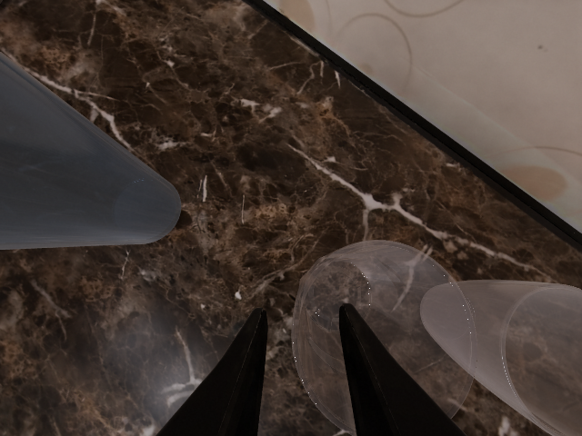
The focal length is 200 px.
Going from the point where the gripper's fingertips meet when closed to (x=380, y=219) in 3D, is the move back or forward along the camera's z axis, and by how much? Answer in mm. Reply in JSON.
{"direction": "forward", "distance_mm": 97}

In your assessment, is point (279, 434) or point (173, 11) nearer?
point (279, 434)

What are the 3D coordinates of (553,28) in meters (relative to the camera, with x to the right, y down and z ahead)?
(0.183, -0.132, 0.139)

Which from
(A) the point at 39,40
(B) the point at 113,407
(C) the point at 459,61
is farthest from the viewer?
(A) the point at 39,40

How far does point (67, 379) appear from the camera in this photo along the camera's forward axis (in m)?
0.160

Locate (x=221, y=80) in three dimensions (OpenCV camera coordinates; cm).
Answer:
(-7.4, -14.6, 21.1)

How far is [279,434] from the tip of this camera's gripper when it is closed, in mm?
142

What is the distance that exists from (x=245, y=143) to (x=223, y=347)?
0.612 feet

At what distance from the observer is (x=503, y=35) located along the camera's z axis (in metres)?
0.155

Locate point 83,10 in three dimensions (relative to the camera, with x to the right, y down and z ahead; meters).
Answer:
(-0.230, -0.230, 0.221)

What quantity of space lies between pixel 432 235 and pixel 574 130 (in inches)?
5.54

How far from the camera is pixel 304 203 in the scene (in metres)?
0.191

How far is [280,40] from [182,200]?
0.206 meters

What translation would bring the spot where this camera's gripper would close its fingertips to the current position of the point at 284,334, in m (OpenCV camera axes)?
(-0.011, 0.054, 0.076)

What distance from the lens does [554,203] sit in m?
0.221

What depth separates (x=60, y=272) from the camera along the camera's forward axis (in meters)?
0.173

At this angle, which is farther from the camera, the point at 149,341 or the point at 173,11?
the point at 173,11

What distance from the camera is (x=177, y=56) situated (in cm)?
21.4

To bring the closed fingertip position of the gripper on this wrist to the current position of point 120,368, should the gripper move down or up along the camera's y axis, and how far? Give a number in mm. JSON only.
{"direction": "down", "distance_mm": 76}

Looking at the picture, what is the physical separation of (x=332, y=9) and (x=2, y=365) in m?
0.450

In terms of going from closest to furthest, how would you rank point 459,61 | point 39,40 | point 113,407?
1. point 113,407
2. point 459,61
3. point 39,40

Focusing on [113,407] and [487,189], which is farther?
[487,189]

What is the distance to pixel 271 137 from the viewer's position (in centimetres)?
20.2

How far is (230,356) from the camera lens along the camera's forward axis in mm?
64

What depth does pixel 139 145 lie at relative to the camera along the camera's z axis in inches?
7.70

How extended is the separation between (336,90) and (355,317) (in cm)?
22.3

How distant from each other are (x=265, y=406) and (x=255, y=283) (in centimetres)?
9.6
